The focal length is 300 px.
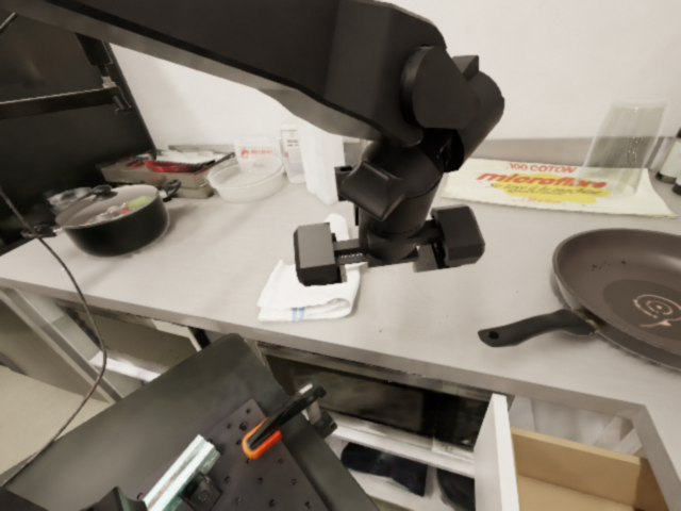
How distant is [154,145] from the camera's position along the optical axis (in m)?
1.40

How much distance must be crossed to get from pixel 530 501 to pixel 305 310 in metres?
0.47

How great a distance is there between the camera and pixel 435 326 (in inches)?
20.34

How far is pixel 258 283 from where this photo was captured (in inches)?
25.99

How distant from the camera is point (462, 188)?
2.976 ft

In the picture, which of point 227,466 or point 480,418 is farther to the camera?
point 480,418

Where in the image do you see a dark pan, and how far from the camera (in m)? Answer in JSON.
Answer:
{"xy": [601, 277], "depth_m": 0.561}

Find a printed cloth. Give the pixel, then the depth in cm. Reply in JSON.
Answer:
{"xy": [469, 182], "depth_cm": 93.1}

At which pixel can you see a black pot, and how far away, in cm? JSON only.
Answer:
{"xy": [87, 242], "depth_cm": 75.9}

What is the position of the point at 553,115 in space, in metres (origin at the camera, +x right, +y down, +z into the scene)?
(0.624, -0.410, 0.889)

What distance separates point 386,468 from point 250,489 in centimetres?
84.0

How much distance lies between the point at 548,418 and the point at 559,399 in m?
0.34

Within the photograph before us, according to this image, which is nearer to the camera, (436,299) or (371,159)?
(371,159)

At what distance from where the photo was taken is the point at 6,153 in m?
0.93

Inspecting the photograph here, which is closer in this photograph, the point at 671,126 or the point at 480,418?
the point at 480,418

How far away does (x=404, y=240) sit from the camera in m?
0.25

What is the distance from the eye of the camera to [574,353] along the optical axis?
1.472ft

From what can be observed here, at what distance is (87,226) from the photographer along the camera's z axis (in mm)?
732

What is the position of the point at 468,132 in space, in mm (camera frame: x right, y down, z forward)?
(90, -87, 214)

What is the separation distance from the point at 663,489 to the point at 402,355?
12.46 inches
